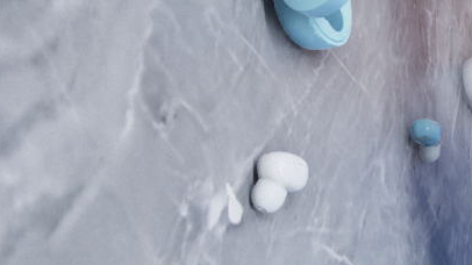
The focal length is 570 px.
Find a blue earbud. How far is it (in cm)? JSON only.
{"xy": [422, 127], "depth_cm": 31.9}
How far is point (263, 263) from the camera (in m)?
0.206
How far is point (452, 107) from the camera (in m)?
0.394
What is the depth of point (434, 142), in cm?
32.7
